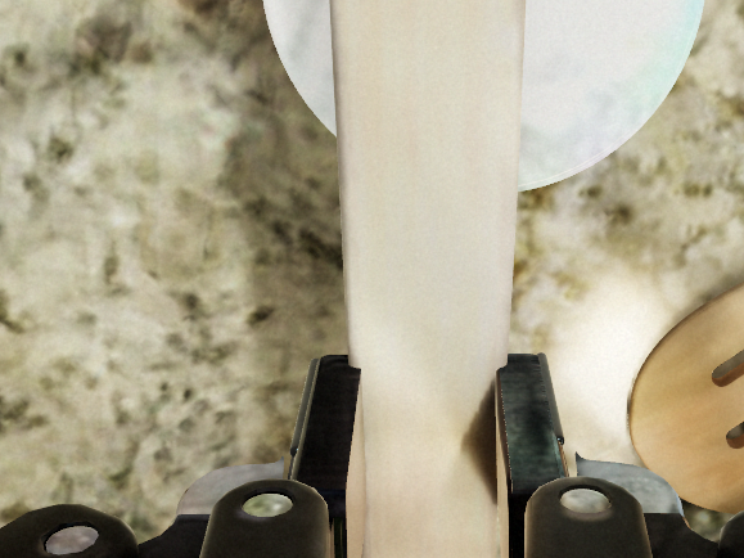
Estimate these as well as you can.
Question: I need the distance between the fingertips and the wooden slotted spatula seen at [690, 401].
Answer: ~132 mm

